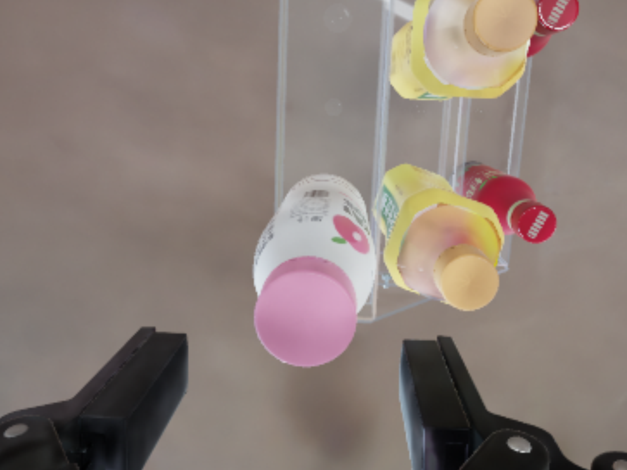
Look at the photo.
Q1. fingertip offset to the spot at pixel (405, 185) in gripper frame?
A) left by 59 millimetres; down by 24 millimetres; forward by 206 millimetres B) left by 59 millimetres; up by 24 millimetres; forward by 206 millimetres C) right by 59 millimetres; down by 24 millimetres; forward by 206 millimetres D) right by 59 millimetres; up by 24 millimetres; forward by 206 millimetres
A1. D

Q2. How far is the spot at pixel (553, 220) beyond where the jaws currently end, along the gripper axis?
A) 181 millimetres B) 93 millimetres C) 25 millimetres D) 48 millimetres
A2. A

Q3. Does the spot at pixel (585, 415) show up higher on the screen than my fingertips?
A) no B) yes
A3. A

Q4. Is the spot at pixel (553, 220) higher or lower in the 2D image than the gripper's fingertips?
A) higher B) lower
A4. A

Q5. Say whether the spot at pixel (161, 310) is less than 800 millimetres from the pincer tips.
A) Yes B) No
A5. A

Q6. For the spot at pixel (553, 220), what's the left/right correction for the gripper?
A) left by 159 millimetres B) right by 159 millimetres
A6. B

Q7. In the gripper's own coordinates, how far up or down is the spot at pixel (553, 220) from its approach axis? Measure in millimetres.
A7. up by 3 millimetres

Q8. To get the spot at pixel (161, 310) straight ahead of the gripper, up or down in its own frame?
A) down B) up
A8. A

